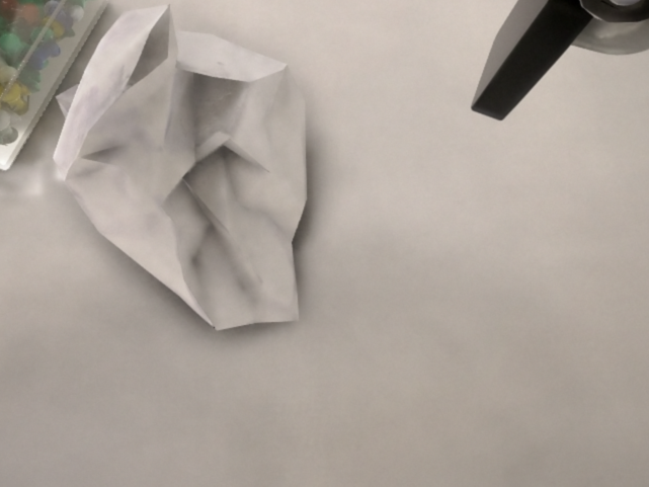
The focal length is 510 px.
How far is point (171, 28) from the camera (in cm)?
15.2
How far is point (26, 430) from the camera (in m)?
0.17
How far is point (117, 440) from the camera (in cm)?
17.0
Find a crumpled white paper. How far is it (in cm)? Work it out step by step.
Location: (176, 124)
Edge pixels: (174, 291), (187, 31)
Size in the image = √((187 − 174)² + (291 − 31)²) = 260 px
Physical size ≈ 9.3 cm
Depth = focal length × physical size / size in the image = 510 × 9.3 / 260 = 18.2 cm
